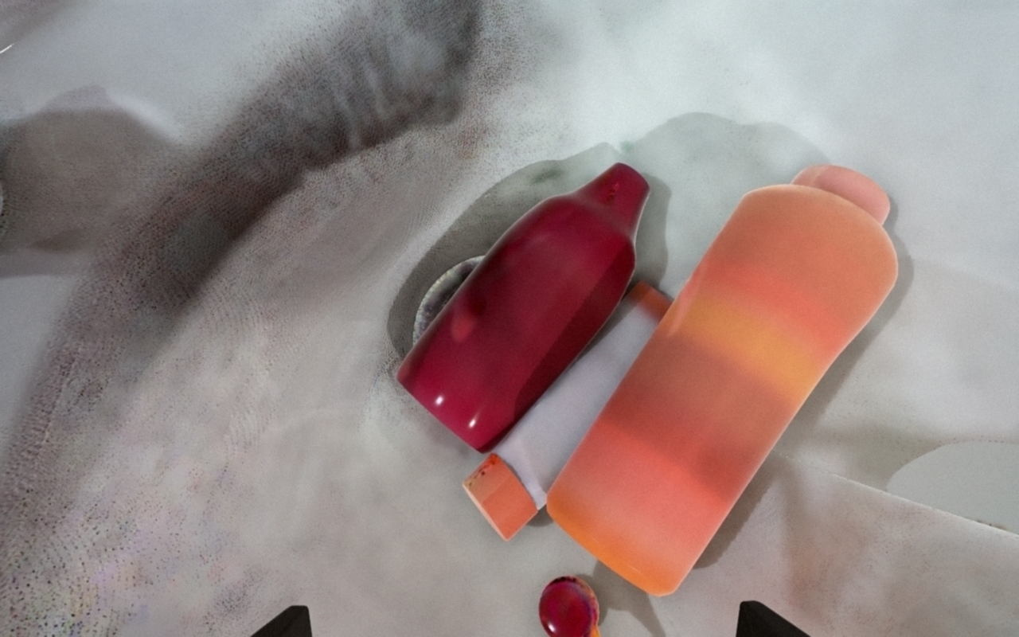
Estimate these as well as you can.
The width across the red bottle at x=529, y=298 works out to 7.7 cm.
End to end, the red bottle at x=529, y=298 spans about 17.8 cm.
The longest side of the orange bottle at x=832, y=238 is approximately 21.2 cm.
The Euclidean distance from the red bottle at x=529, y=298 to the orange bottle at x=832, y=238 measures 14.1 cm.
